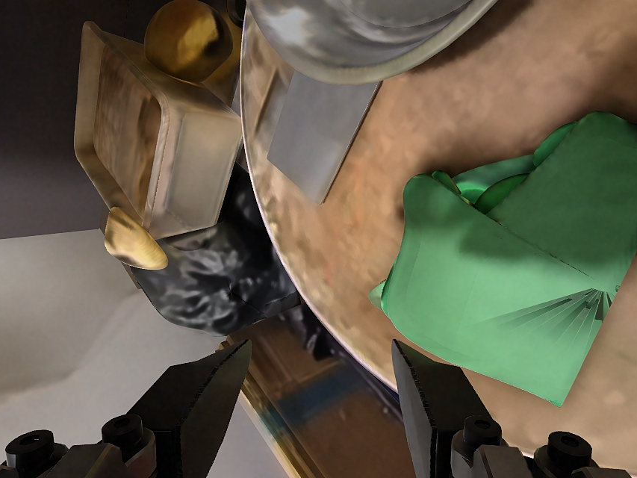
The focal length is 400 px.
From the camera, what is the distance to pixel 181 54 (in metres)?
0.401

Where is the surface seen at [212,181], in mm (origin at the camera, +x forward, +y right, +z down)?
(441, -115, -63)

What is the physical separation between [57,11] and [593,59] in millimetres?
622

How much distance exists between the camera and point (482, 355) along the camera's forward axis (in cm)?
20.6

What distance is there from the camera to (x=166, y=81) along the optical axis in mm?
407

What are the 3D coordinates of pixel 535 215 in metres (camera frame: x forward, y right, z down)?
(0.178, 0.101, -0.011)

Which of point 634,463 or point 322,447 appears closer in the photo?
point 634,463

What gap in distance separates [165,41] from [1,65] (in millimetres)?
287

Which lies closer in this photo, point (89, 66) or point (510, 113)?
point (510, 113)

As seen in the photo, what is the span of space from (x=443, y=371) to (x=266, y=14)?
207 millimetres

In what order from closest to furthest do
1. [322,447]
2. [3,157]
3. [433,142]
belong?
[433,142] < [322,447] < [3,157]

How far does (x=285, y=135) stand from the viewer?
0.994ft

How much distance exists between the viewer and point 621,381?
6.91 inches

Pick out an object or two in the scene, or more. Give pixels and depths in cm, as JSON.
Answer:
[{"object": "green cloth", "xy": [457, 289], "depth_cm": 20.8}, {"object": "shiny golden-brown ball", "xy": [174, 50], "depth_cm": 40.0}, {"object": "cleaver", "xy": [316, 138], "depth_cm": 28.1}]

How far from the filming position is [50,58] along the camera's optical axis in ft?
1.836

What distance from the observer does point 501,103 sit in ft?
0.644

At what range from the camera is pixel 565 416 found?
19.4cm

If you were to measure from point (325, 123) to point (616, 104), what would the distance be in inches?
6.53
